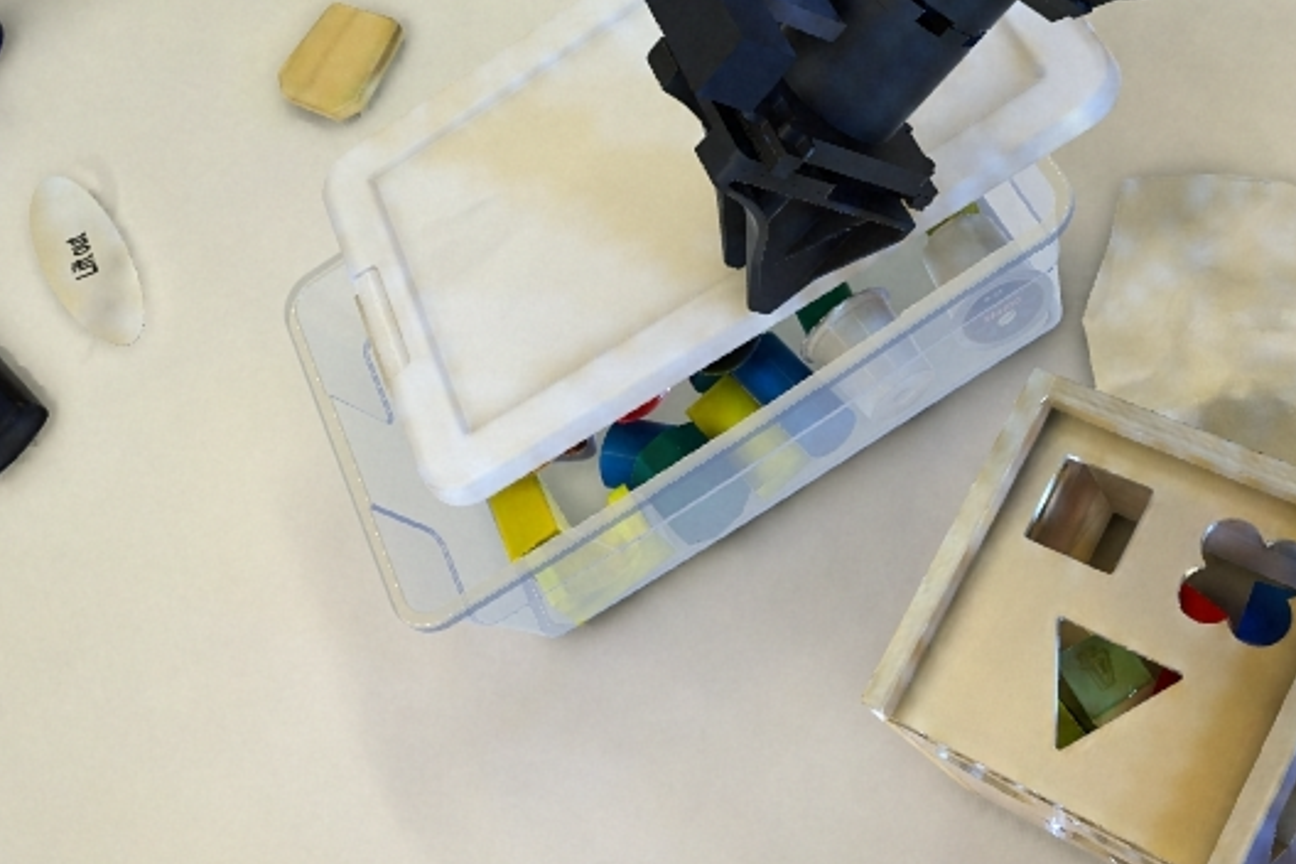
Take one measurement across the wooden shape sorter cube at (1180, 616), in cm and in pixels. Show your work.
True size ≈ 16.1 cm
Edges: (1064, 839), (1266, 454)
Apparent size = sqrt((1266 - 1064)^2 + (839 - 454)^2) = 435 px
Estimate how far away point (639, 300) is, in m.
0.798
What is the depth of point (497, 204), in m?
0.856
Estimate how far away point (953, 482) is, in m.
0.848
